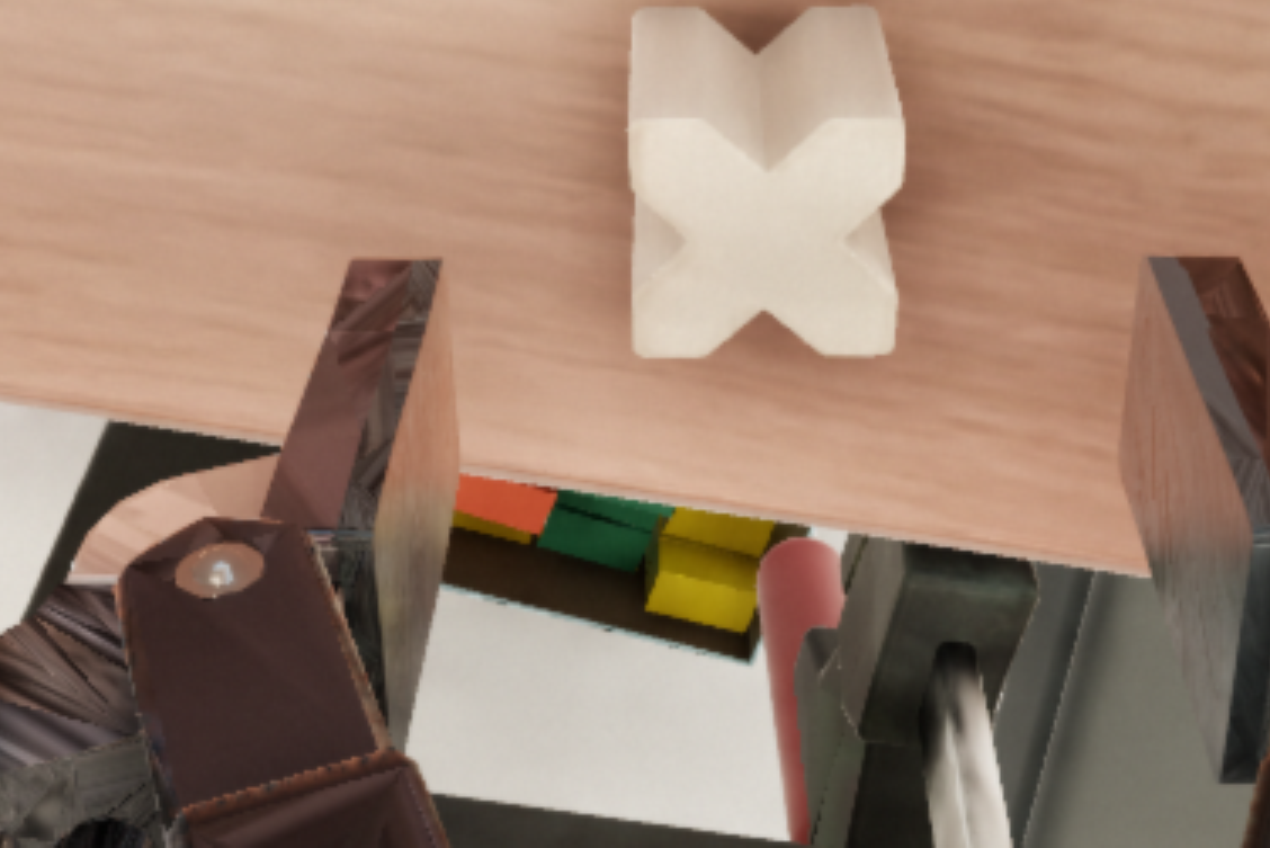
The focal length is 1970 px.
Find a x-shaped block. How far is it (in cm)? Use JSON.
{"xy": [751, 187], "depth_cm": 16.9}
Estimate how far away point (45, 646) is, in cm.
11.5
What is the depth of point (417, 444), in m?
0.138
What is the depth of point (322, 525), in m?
0.121
